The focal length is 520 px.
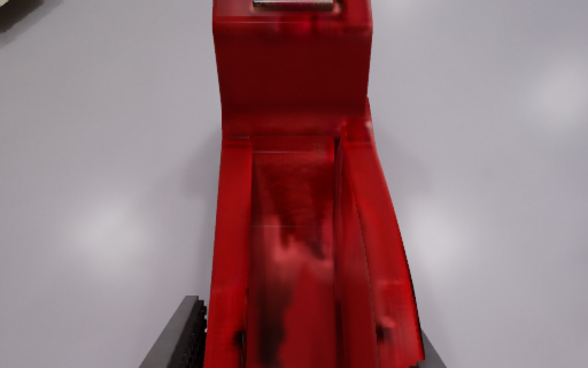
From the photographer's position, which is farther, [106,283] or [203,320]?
[106,283]

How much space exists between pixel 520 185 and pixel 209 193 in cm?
15.1

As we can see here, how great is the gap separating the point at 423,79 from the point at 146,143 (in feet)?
0.481

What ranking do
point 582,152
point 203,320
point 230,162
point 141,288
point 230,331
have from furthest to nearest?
point 582,152 → point 141,288 → point 230,162 → point 203,320 → point 230,331

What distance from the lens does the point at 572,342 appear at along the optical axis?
22.7 centimetres

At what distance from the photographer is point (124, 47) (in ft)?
0.923

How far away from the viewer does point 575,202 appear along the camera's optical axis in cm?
24.9

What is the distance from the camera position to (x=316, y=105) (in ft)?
0.648

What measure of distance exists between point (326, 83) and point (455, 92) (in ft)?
0.360

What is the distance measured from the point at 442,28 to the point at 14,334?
261 millimetres

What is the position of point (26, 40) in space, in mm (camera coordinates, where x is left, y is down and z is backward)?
(146, -78, -283)

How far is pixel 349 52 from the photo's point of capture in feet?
0.578

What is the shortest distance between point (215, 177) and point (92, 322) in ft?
0.282

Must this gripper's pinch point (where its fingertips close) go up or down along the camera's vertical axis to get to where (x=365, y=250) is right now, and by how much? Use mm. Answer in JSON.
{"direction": "up", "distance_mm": 28}

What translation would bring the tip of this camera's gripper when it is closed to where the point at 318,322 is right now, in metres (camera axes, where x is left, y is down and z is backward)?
(-0.010, 0.007, -0.024)

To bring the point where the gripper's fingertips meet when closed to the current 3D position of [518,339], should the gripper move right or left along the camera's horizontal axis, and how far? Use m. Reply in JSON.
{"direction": "right", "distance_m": 0.099}

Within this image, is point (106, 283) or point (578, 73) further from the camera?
point (578, 73)

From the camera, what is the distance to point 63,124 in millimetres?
265

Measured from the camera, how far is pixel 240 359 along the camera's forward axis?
0.138 metres

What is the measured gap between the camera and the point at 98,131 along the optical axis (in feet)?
0.866

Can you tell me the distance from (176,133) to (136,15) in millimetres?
78

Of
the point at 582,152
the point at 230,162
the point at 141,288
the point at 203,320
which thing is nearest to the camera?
the point at 203,320

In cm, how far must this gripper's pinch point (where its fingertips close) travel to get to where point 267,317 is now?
2.7

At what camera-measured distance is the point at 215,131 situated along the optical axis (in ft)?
0.864

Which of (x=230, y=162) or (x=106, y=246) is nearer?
(x=230, y=162)

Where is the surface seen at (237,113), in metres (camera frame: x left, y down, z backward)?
(0.022, -0.027, -0.200)

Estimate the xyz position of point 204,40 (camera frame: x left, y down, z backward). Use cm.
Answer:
(4.8, -7.8, -28.2)
